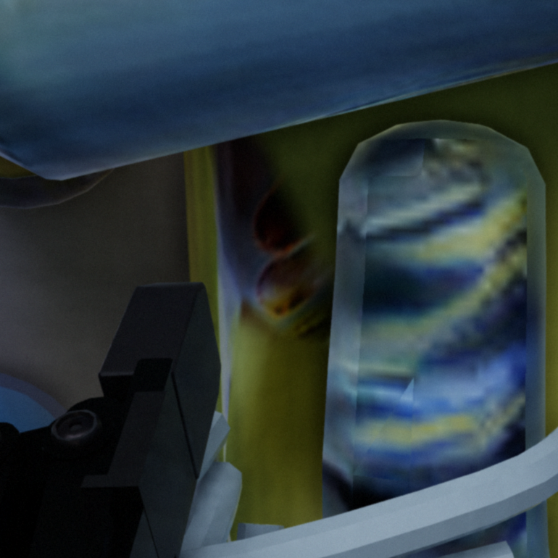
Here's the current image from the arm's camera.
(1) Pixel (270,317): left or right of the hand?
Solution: left
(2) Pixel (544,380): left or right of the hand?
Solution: right
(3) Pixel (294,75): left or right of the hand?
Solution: left
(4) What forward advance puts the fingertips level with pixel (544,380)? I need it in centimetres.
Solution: about 1.8 centimetres
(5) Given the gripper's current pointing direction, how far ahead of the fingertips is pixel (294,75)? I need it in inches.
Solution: about 0.4 inches
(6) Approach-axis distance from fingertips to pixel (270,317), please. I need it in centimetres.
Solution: about 3.9 centimetres
